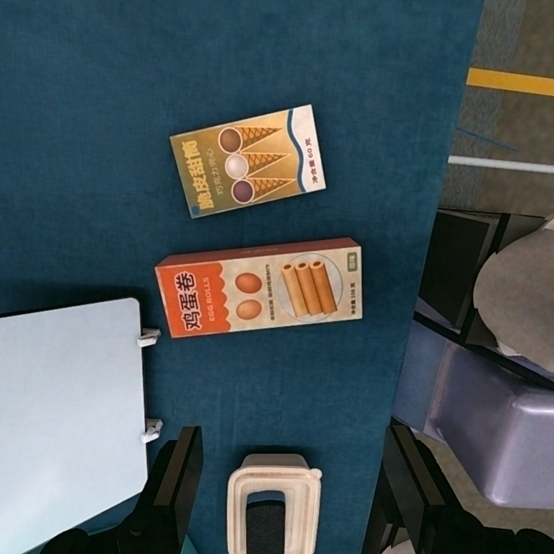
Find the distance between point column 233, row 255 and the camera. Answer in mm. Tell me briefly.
About 380 mm from the camera.
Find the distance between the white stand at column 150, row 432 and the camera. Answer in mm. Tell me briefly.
About 454 mm from the camera.
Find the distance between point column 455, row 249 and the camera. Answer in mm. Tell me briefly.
About 480 mm from the camera.
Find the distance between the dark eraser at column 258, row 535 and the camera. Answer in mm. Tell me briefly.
About 460 mm from the camera.
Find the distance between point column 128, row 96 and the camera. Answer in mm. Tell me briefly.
About 365 mm from the camera.
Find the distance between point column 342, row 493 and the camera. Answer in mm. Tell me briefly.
About 533 mm from the camera.
